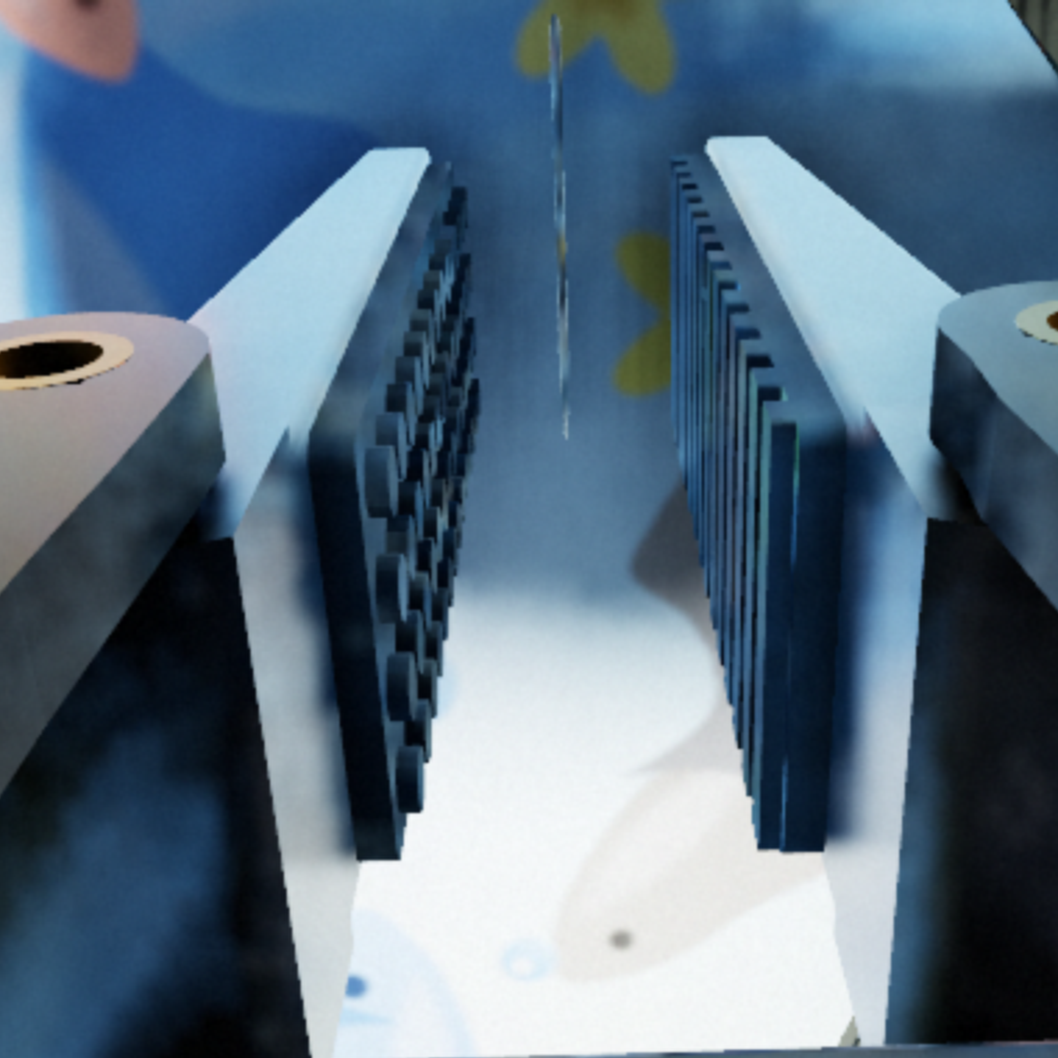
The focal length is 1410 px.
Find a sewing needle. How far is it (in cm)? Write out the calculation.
Position in the image: (558, 93)
Edges: (554, 14), (564, 425)
Size in pixels = sqrt((564 - 554)^2 + (425 - 14)^2) = 411 px
True size: about 3.4 cm
Depth = focal length * true size / size in pixels = 1410 * 3.4 / 411 = 11.7 cm
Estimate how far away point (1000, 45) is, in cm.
11.4
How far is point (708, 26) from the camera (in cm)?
11.3
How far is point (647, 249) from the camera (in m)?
0.12
